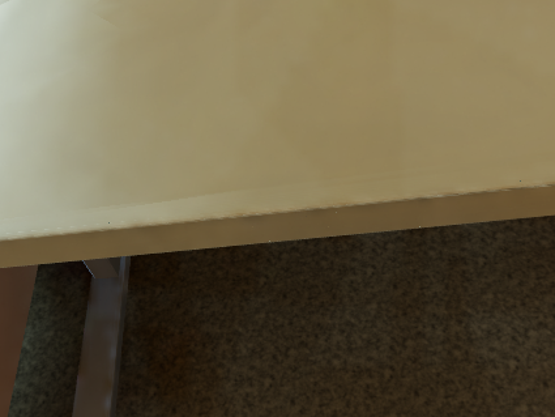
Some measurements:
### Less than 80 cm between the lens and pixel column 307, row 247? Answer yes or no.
No.

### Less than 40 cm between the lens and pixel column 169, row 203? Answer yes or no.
Yes.

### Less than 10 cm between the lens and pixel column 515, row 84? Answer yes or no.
No.

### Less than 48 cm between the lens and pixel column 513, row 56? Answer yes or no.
Yes.

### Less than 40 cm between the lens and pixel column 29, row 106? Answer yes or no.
Yes.

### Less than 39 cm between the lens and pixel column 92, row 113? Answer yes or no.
Yes.

